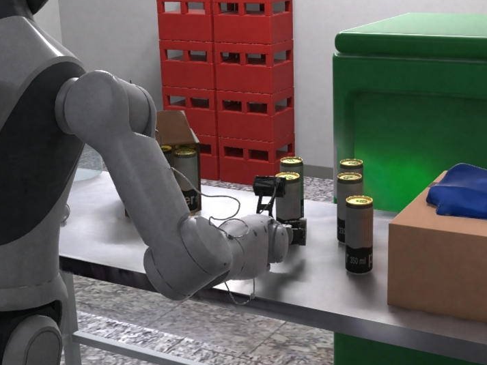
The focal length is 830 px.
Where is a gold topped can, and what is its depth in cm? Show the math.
Position in the image: (359, 230)
Edge pixels: (359, 195), (359, 274)
Apparent size = 274 - 195 = 79 px
Physical size ≈ 16.2 cm
Depth = focal length * physical size / apparent size = 830 * 16.2 / 79 = 170.2 cm
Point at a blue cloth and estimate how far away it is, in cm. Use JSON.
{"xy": [480, 191], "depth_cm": 157.3}
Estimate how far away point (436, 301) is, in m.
1.51
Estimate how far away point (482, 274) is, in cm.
145.5
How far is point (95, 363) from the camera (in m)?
3.10
